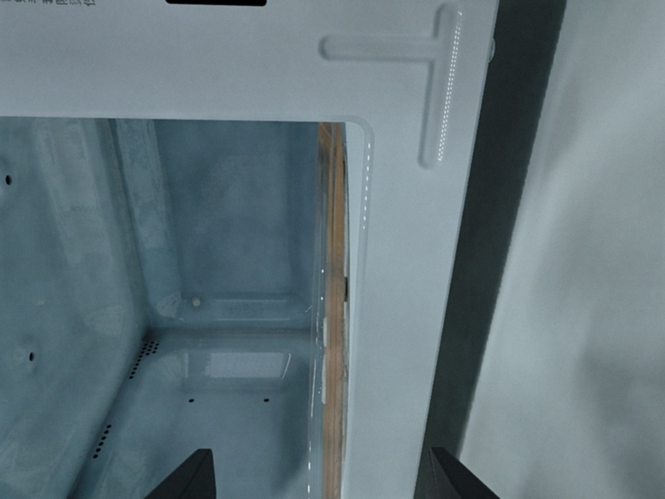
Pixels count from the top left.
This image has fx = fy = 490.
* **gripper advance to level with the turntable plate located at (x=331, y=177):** 8 centimetres
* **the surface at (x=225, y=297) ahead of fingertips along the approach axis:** 36 centimetres
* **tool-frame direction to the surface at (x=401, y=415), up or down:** down
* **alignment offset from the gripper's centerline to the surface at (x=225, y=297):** left: 10 centimetres, down: 13 centimetres
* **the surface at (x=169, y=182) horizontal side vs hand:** left
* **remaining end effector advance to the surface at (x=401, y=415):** 7 centimetres
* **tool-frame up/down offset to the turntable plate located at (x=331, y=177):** up: 5 centimetres
